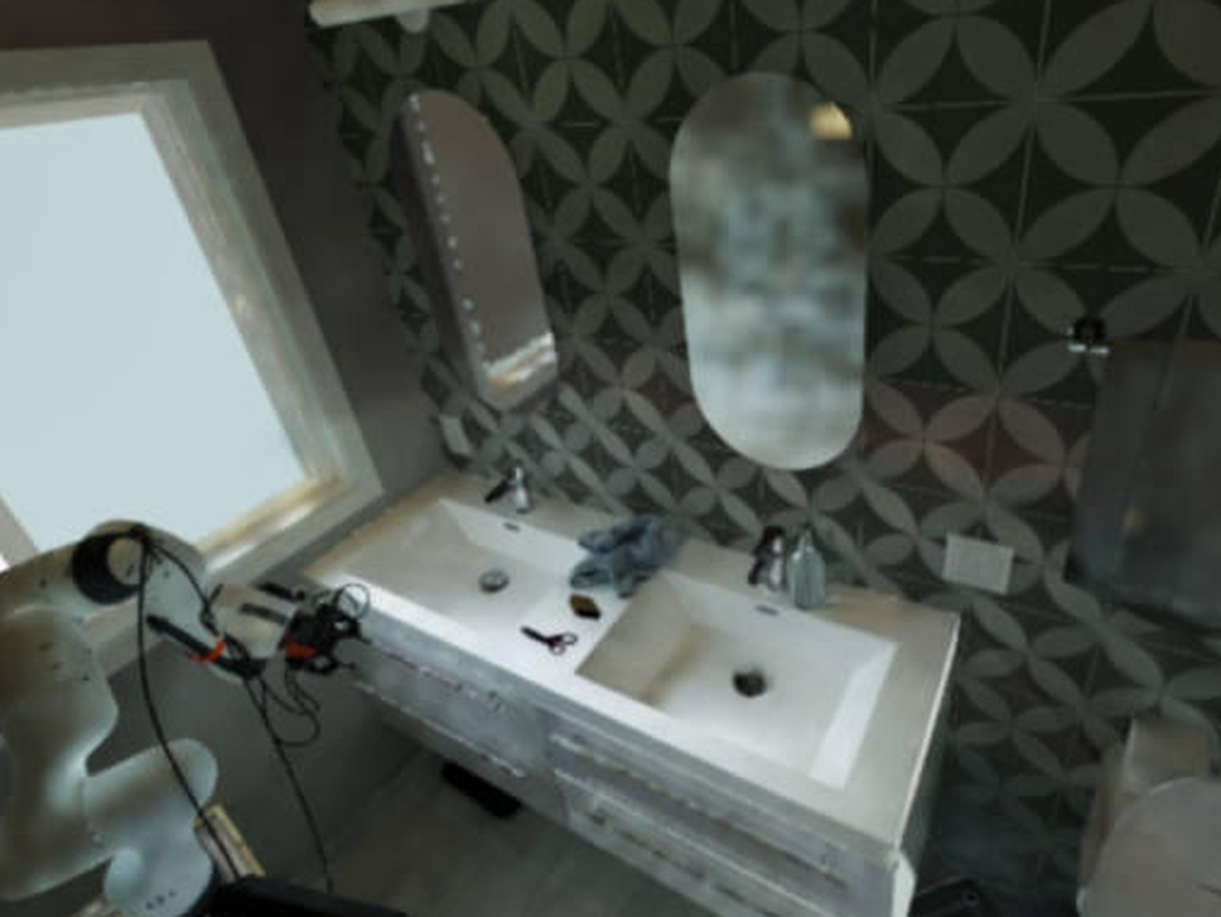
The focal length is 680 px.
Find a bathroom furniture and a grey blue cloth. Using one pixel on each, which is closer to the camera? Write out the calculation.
Bathroom furniture: at (664, 787), depth ≈ 128.3 cm
Grey blue cloth: at (631, 544), depth ≈ 153.3 cm
Compare the depths: 128.3 < 153.3
Answer: bathroom furniture
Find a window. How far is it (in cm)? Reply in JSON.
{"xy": [54, 336], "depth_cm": 129.4}
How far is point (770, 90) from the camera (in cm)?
106.0
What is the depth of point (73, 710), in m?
0.898
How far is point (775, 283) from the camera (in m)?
1.213
